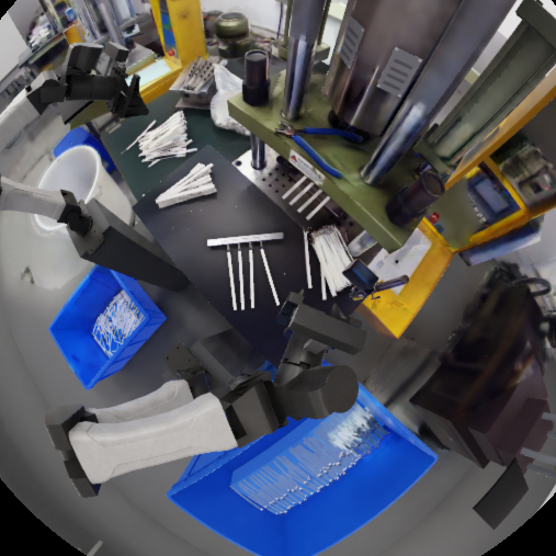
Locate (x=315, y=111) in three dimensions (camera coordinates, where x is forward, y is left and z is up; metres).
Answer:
(0.412, -0.073, 0.325)

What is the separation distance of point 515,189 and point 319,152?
18.31 inches

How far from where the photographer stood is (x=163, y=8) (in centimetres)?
54.9

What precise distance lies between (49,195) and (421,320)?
79.78 inches

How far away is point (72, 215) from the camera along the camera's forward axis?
1.611ft

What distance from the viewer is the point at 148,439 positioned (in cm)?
20.2

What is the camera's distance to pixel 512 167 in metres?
0.329

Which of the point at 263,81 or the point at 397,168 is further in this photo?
the point at 397,168

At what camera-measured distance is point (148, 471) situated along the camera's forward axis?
1.301 m

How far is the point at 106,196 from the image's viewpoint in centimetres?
113.7

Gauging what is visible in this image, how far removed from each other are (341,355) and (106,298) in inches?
61.80

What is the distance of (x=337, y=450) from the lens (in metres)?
0.698

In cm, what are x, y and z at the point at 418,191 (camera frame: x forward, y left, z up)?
(29.4, -19.4, 11.5)

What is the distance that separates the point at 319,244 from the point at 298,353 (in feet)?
1.090

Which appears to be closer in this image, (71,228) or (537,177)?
(537,177)

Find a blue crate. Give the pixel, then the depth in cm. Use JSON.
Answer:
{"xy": [98, 288], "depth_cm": 126.6}

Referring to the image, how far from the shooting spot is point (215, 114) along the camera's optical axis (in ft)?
2.259

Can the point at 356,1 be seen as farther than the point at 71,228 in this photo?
No
